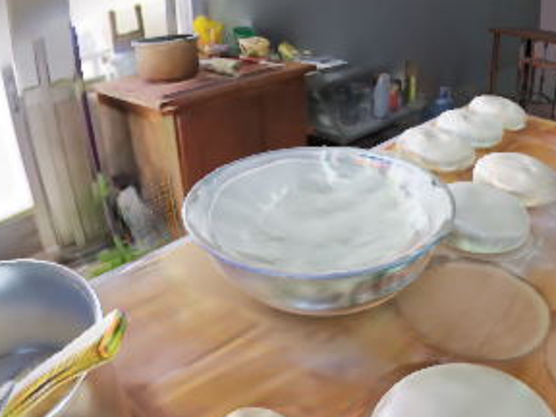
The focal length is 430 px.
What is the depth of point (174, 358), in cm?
25.2
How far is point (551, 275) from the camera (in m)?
0.304
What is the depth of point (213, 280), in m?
0.326
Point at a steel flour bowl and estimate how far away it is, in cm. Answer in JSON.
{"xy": [379, 219], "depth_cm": 34.7}
